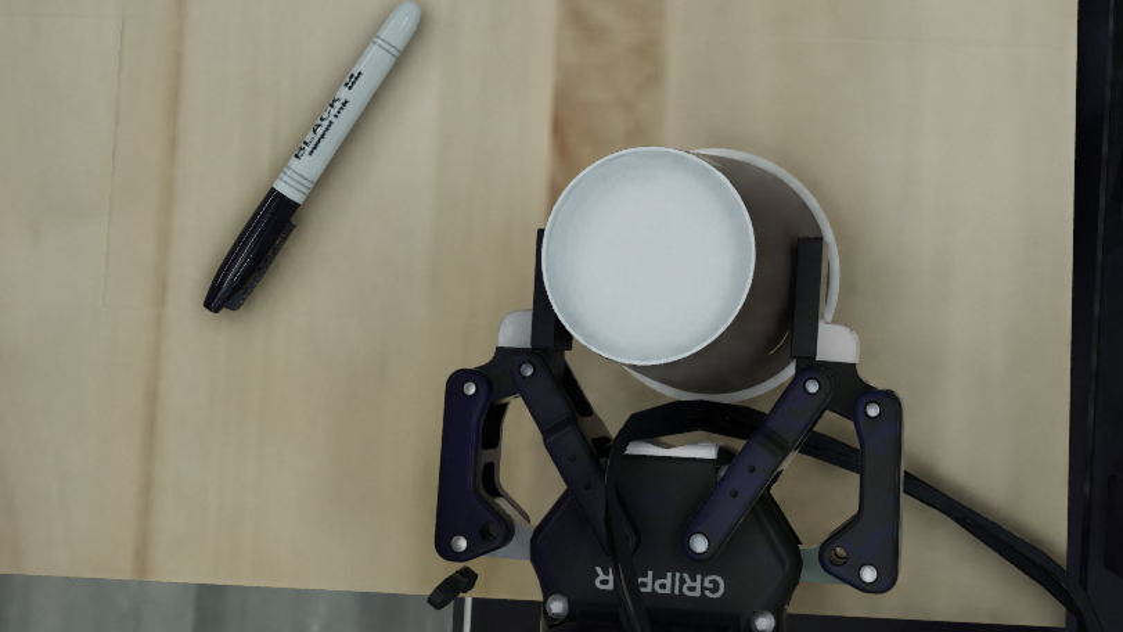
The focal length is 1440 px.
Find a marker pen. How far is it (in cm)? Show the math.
Location: (335, 125)
Edges: (286, 195), (414, 3)
Apparent span = √((414 − 286)² + (195 − 3)²) = 231 px
Actual span ≈ 8.5 cm
Depth = focal length × actual span / apparent span = 1440 × 8.5 / 231 = 53.0 cm
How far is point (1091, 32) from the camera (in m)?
1.408
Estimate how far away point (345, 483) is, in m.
0.534
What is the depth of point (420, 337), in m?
0.536
